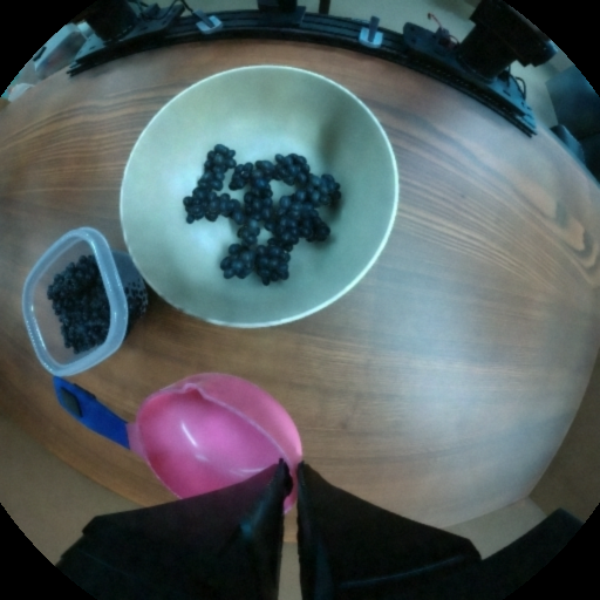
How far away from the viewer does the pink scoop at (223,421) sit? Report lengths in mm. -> Around 111 millimetres
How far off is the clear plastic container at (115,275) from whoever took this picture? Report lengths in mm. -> Around 162 millimetres
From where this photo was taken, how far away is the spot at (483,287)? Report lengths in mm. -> Around 238 millimetres
